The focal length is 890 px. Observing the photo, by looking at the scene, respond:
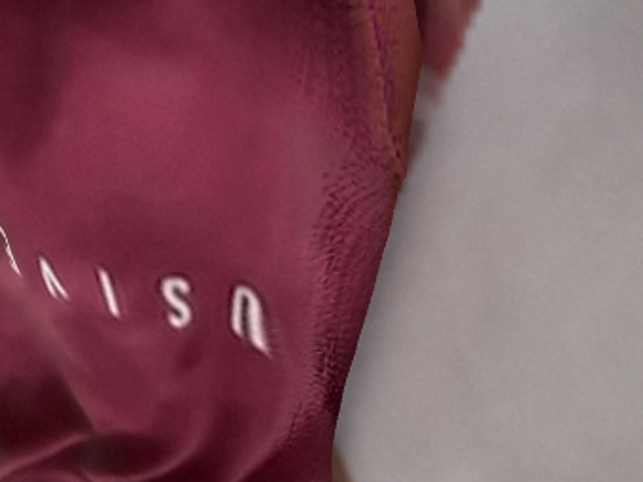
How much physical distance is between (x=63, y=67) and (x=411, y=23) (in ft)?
0.177

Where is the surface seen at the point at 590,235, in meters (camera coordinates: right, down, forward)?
(0.038, 0.000, 0.134)

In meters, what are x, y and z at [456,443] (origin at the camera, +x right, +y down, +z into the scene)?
(0.022, 0.033, 0.147)

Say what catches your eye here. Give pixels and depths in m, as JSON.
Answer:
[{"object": "folded maroon shirt", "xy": [182, 361], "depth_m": 0.160}]

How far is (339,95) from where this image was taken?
0.458 feet

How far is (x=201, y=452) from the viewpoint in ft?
0.548

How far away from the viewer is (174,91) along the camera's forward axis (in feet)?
0.443

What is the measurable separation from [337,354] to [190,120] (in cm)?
5.3

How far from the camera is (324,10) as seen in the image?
130 mm

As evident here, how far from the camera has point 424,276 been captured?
0.153 m

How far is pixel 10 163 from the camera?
0.153 metres

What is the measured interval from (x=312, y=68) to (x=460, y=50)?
0.025m

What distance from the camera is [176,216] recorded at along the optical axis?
5.91 inches

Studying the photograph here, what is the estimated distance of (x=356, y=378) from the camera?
167mm

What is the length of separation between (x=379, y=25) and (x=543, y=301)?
0.047m
